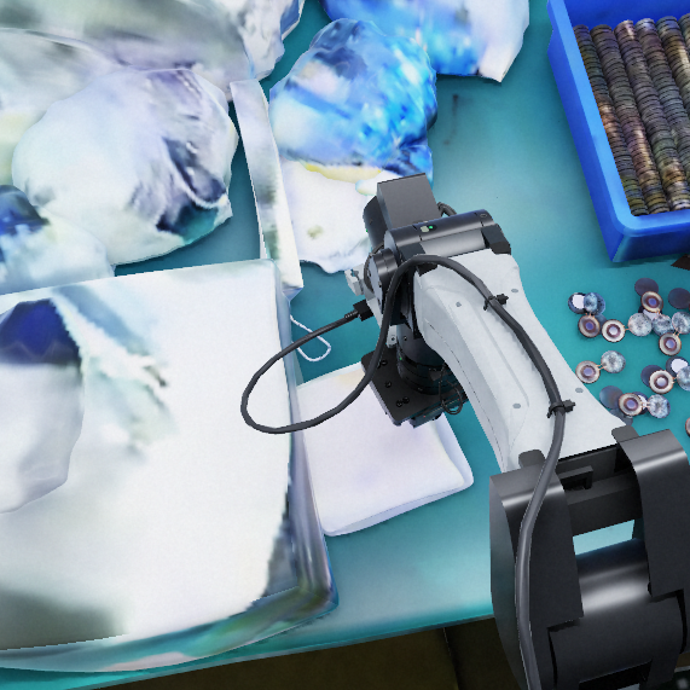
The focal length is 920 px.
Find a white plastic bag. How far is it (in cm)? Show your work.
Position in the image: (169, 538)
Edges: (78, 282), (133, 670)
Size in pixels = √((133 − 78)² + (670 − 282)²) = 392 px
True size ≈ 35.2 cm
Distance from the camera = focal length × true size / size in pixels = 920 × 35.2 / 392 = 82.6 cm
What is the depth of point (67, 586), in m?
0.752
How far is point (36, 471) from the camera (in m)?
0.774
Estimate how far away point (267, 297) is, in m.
0.852
